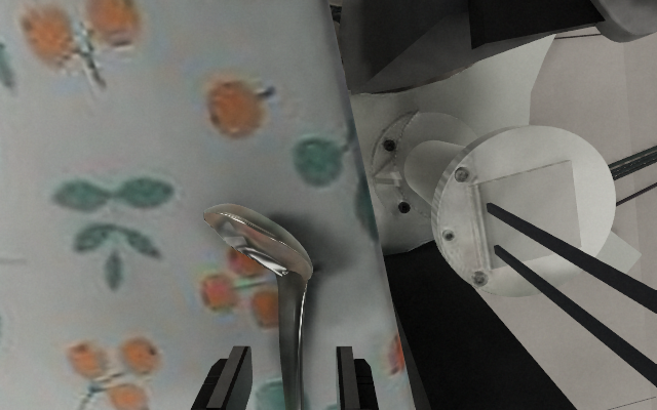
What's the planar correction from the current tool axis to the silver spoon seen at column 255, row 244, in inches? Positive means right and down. (-0.7, -1.9)
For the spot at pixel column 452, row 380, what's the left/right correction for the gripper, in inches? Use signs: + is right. 6.4
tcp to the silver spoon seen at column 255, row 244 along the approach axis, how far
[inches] 1.0
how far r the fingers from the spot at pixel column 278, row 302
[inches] 1.4
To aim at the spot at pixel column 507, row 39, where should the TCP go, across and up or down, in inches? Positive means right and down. (3.4, -5.3)
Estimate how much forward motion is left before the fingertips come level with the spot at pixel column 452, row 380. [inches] 9.5
